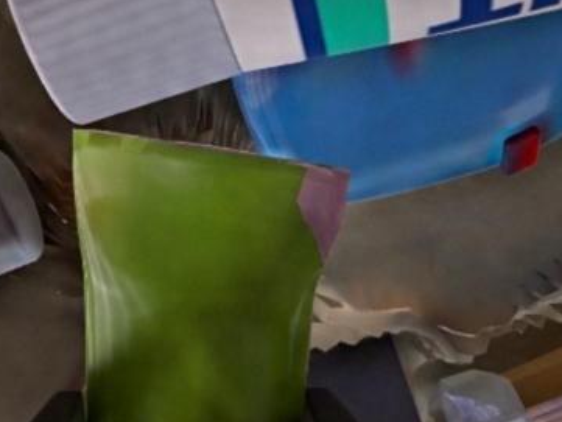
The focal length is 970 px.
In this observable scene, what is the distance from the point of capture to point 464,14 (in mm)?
159

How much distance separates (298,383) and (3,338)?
0.117m

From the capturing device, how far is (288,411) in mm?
102

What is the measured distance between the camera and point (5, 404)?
0.191 meters

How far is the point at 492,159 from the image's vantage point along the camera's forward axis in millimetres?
191

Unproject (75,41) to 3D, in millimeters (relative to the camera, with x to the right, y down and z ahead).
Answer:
(-32, -26, 148)

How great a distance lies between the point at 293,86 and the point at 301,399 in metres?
0.086

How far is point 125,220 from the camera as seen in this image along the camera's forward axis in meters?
0.094

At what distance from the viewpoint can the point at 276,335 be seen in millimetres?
97

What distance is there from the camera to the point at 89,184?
0.305 feet

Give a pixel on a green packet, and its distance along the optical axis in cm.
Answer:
[179, 332], 9.7 cm

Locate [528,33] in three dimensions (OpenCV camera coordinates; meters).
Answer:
(0.044, -0.032, 0.176)

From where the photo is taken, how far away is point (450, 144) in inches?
7.33

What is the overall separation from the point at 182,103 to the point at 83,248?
96mm
